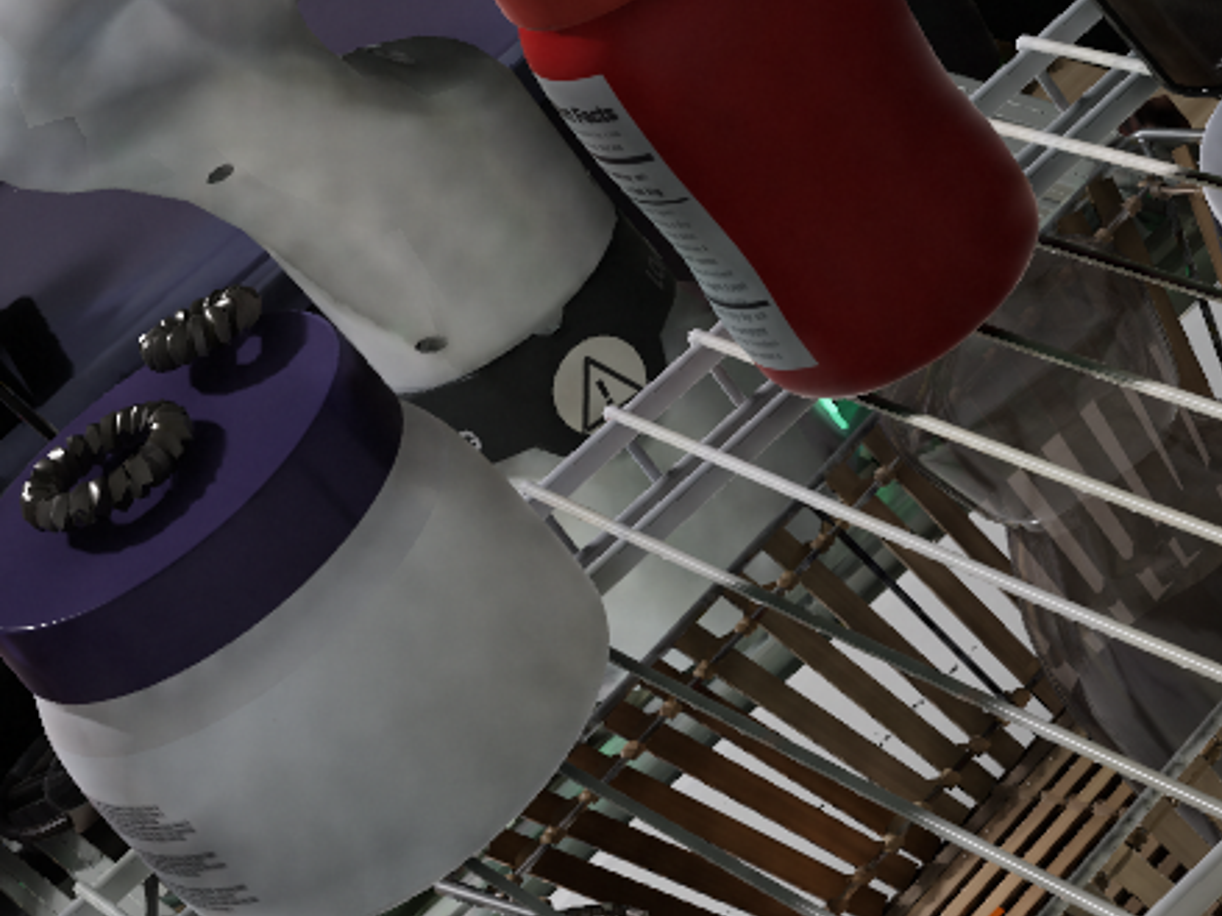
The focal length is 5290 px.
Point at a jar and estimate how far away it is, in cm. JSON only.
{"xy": [716, 112], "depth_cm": 102.4}
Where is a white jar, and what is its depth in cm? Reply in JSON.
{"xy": [352, 817], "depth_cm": 99.9}
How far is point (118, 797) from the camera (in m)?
1.008
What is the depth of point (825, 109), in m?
1.031
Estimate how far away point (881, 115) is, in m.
1.040
